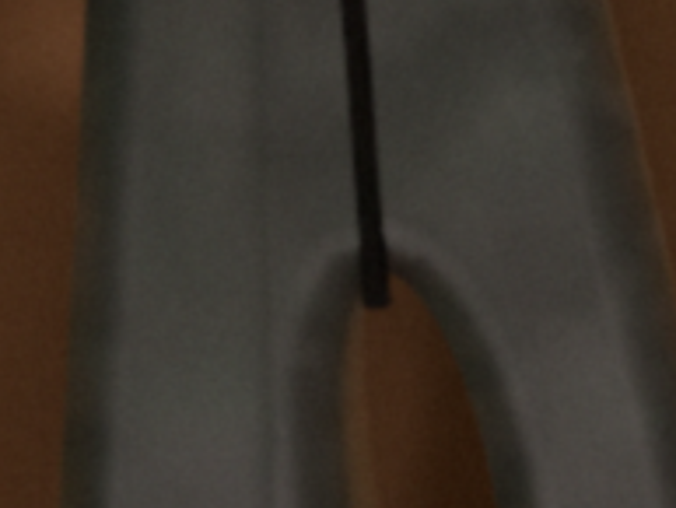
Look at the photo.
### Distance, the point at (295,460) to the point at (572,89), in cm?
1.2 centimeters.

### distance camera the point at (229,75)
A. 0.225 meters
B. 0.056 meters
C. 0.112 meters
B. 0.056 meters

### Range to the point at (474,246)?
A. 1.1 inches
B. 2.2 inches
B. 2.2 inches

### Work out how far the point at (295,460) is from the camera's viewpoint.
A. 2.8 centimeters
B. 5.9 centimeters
B. 5.9 centimeters

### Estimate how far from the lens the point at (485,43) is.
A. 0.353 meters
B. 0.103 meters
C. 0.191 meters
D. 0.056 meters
D. 0.056 meters

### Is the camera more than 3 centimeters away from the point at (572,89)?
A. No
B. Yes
B. Yes

